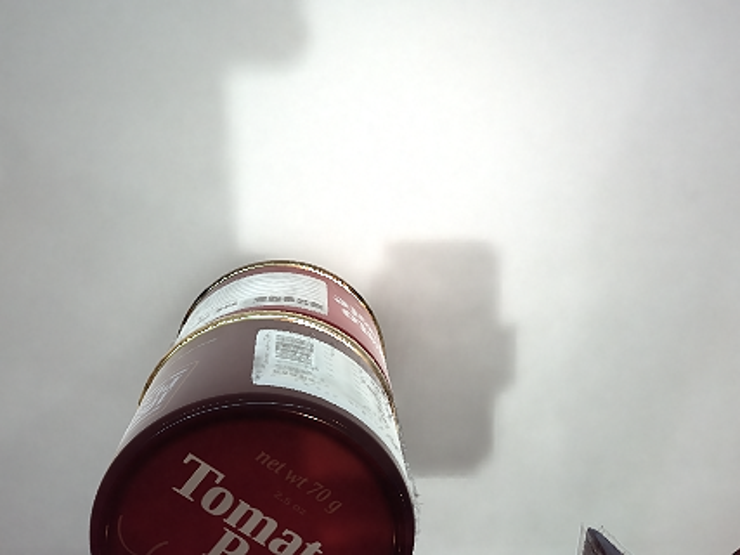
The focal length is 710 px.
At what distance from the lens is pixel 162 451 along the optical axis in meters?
0.109

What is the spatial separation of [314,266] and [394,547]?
3.18 inches

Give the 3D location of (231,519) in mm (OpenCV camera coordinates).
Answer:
(-22, 38, 113)

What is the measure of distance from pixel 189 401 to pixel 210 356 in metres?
0.017

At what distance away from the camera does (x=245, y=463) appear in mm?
110

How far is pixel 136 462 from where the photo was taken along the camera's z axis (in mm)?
108

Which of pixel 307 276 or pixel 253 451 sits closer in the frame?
pixel 253 451

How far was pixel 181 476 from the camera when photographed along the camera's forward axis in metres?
0.110

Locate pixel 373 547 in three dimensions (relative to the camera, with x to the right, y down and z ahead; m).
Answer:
(0.001, 0.044, 0.116)

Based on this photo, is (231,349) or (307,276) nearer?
(231,349)

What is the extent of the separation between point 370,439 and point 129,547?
0.042 m

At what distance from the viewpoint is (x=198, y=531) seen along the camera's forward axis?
0.113m

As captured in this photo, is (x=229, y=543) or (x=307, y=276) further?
(x=307, y=276)

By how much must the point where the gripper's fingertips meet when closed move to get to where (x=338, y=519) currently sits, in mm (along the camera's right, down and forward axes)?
(9, -2, 10)

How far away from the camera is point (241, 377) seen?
0.373ft

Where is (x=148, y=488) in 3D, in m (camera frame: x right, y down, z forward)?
(-0.034, 0.033, 0.110)

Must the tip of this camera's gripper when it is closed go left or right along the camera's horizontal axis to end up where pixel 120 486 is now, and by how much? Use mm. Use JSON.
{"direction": "left", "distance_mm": 24}

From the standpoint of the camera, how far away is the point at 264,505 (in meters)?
0.113

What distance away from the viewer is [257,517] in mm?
113

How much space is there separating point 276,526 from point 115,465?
0.088 ft

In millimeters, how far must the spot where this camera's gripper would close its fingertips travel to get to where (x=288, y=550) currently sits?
11

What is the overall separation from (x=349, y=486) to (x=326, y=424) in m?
0.012

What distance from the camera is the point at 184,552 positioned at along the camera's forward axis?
11.4cm
